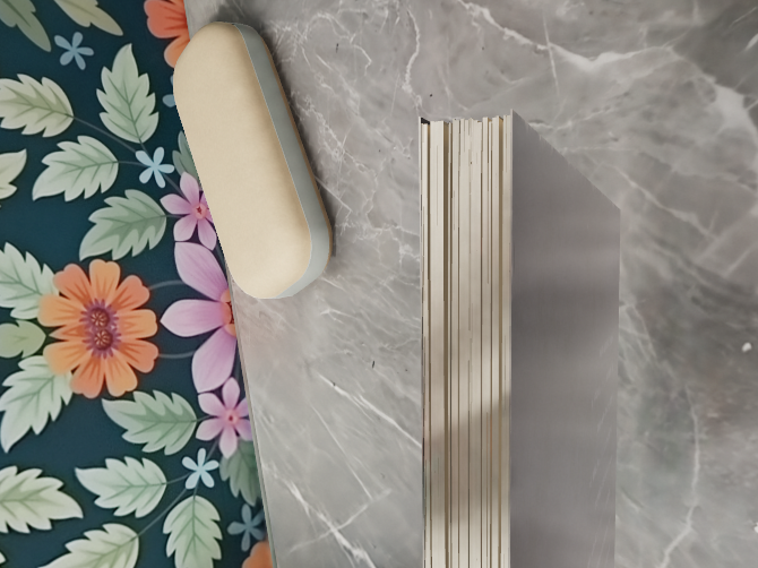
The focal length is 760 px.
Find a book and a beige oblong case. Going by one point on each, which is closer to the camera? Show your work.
Book: pixel (515, 411), depth ≈ 10.6 cm
Beige oblong case: pixel (234, 103), depth ≈ 46.1 cm
Comparison: 10.6 < 46.1
Closer to the camera: book
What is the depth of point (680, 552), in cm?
33.5
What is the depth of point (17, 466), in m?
0.538
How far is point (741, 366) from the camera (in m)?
0.305
